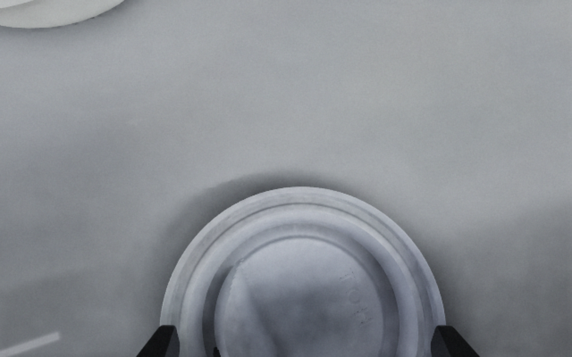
Point (x=381, y=306) is less than 9 centimeters from camera, true? Answer: no
Point (x=310, y=223): more than 7 centimeters from the lens or not? Answer: yes
Depth reading at point (x=369, y=226)? Use cm. Reply in plain English. Answer: Its depth is about 14.8 centimeters.
Which one is farther, camera-wise: point (x=433, y=354) or point (x=281, y=285)? Reply in plain English. Answer: Point (x=281, y=285), I'd say.
the depth at point (x=297, y=344)? Use cm. Reply in plain English. Answer: 15.1 centimeters.
Compute the depth of point (x=319, y=295) in camera coordinates. Use cm. Reply in plain English. Answer: It's 15.5 centimeters away.
